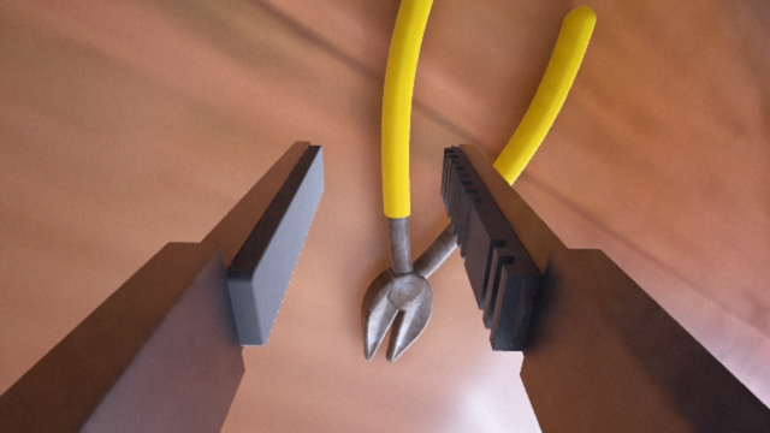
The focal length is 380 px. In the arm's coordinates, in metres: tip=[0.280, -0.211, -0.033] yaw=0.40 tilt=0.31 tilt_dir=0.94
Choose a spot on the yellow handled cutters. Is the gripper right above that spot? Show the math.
Yellow handled cutters: at (408, 285)
Spot straight below the gripper: (346, 143)
Offset right in the picture ≈ 0.022 m
Offset up in the picture ≈ -0.056 m
Picture right, in the arm's axes = (cos(yaw), sin(yaw)) = (cos(0.40), sin(0.40)) = (0.921, 0.389)
Picture up, in the arm's axes = (-sin(yaw), cos(yaw)) = (-0.389, 0.921)
Move = offset right × picture right + offset up × picture up = 0.022 × (0.921, 0.389) + (-0.056) × (-0.389, 0.921) = (0.042, -0.043) m
New position = tip + move = (0.280, -0.211) + (0.042, -0.043) = (0.322, -0.254) m
Length of the move = √(0.042² + (-0.043)²) = 0.060 m
Lined up (within 0.02 m)? 0.060 ≥ 0.02, so no
